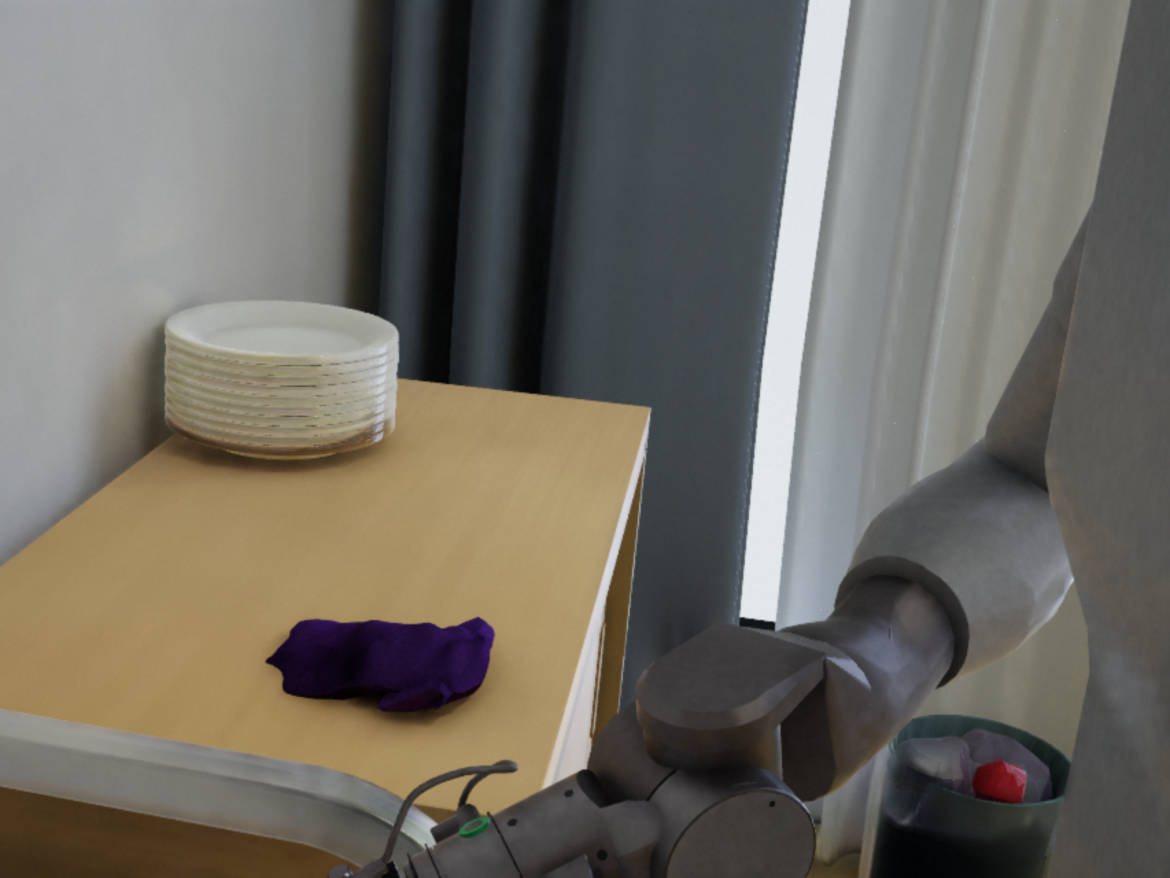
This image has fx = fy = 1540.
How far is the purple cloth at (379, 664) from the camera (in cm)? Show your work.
Physical size ≈ 13.0 cm
Edges: (272, 666), (487, 664)
Apparent size = √((487 - 272)² + (666 - 664)²) = 215 px
Depth = focal length × physical size / apparent size = 1540 × 13.0 / 215 = 93.1 cm
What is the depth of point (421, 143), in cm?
180.2
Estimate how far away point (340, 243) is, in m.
1.862
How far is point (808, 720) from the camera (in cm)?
64.9
